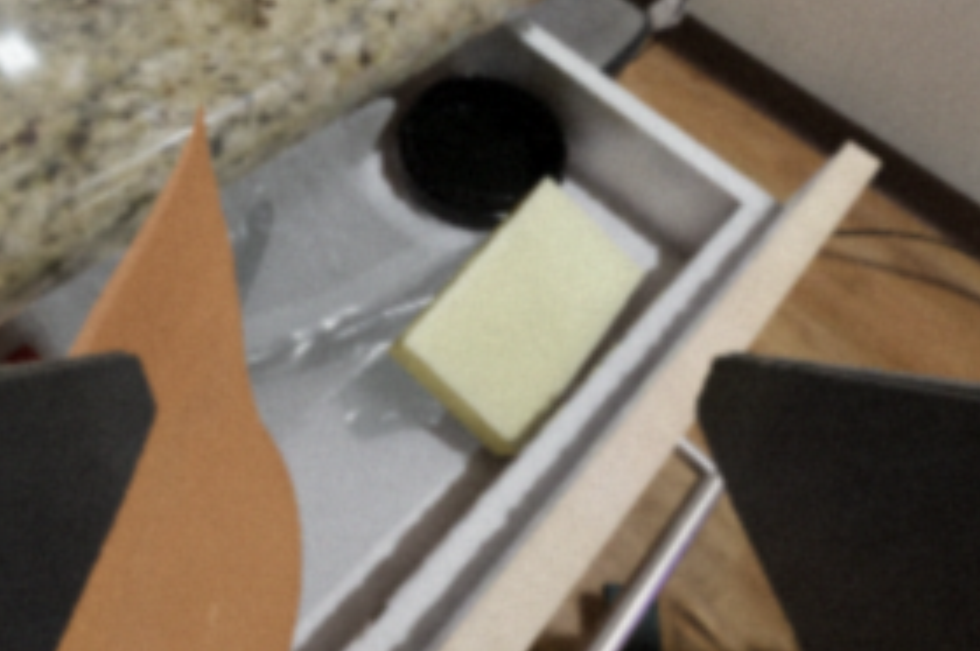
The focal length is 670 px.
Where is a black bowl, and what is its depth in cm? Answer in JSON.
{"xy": [449, 166], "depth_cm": 38.1}
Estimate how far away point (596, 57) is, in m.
0.590
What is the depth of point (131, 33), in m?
0.231
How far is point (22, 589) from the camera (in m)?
0.063
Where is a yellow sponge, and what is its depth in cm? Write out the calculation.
Location: (526, 281)
Edge pixels: (446, 408), (604, 231)
Span in pixels = √((604 - 446)² + (408 - 231)²) = 237 px
Actual span ≈ 11.4 cm
Depth = focal length · actual span / span in pixels = 670 · 11.4 / 237 = 32.2 cm
